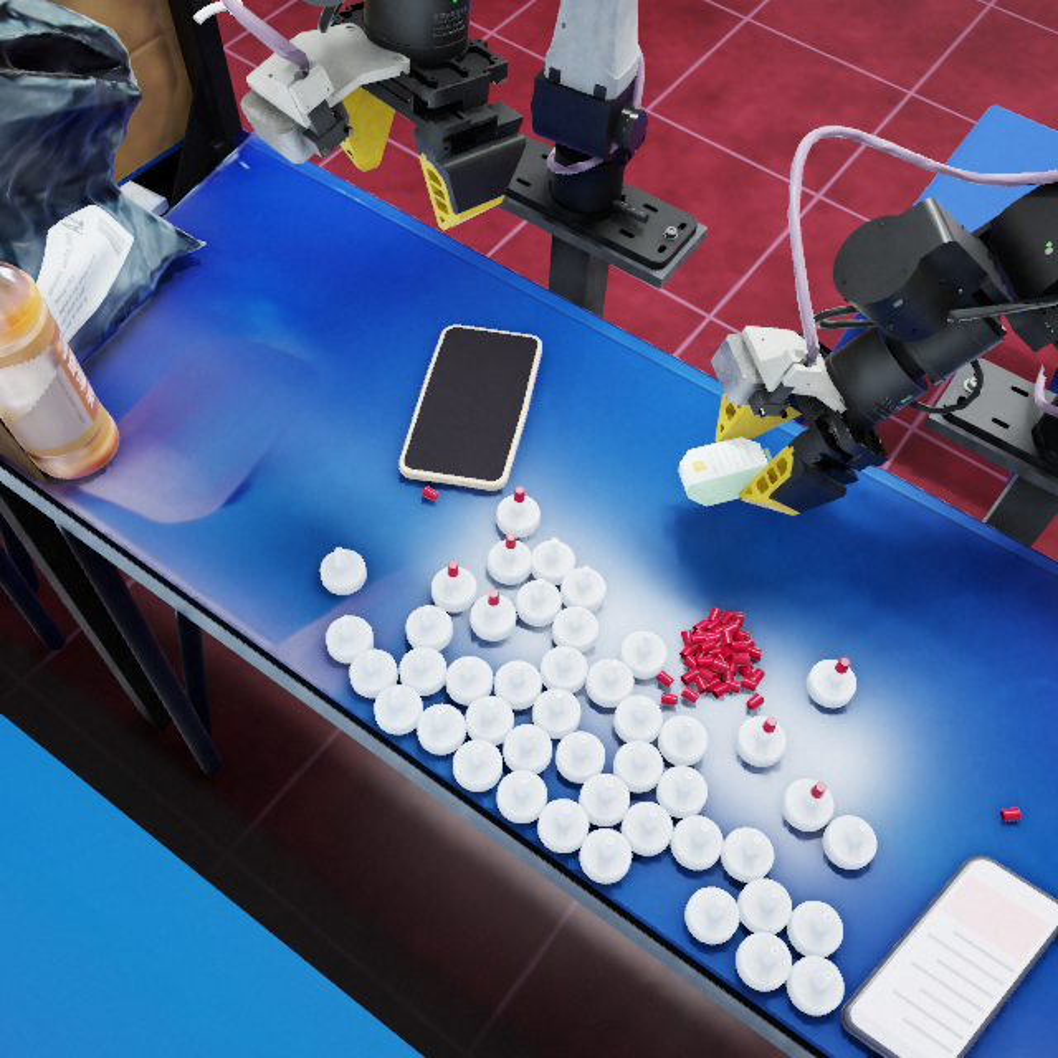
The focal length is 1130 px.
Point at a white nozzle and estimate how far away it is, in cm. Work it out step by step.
Location: (445, 729)
Edge pixels: (424, 747), (459, 711)
Span in pixels = √((459 − 424)² + (747 − 711)²) = 50 px
Real span ≈ 3.3 cm
Distance from the camera = focal length × real span / span in pixels = 1130 × 3.3 / 50 = 74.6 cm
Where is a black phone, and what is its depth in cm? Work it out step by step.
Location: (495, 397)
Edge pixels: (421, 392), (524, 422)
Span in pixels = √((524 − 421)² + (422 − 392)²) = 107 px
Real span ≈ 8.6 cm
Distance from the camera = focal length × real span / span in pixels = 1130 × 8.6 / 107 = 90.8 cm
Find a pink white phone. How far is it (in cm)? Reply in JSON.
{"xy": [986, 962], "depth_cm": 68.1}
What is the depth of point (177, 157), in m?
1.111
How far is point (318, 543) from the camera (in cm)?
83.1
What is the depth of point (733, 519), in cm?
85.5
